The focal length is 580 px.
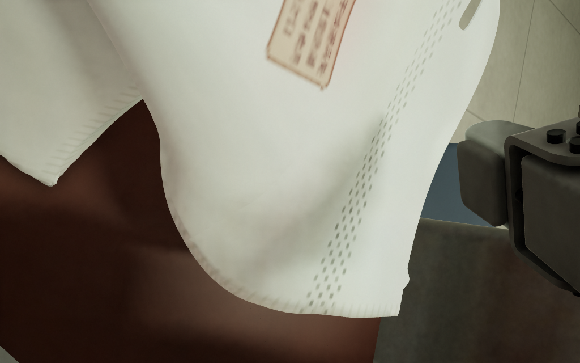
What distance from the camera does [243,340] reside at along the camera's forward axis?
335 mm

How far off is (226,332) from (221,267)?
6.32 inches

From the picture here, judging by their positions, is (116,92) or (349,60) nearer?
(349,60)

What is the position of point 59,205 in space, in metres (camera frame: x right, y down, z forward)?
(-0.101, 0.010, 0.255)

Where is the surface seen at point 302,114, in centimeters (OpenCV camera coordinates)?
(0.3, -1.6, 13.6)

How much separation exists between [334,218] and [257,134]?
0.230ft

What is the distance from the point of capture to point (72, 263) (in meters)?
0.261

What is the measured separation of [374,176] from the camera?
212 millimetres

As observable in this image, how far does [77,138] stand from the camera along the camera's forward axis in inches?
8.55

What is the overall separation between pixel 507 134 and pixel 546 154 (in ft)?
0.088

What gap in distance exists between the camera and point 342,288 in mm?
215

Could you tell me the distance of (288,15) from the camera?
0.395 feet

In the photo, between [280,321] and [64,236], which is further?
[280,321]

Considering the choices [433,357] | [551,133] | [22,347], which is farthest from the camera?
[433,357]

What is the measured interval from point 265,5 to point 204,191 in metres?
0.058

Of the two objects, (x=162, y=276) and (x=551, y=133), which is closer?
(x=551, y=133)

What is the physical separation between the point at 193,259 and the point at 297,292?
0.123 meters

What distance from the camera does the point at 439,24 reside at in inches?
7.78

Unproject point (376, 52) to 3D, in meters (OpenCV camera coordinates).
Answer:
(0.023, -0.035, 0.157)

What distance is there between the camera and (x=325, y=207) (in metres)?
0.181

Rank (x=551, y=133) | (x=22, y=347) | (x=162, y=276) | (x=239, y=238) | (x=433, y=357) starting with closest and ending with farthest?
(x=551, y=133), (x=239, y=238), (x=22, y=347), (x=162, y=276), (x=433, y=357)

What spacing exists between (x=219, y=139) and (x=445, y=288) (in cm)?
38.8

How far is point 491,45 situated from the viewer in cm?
24.1
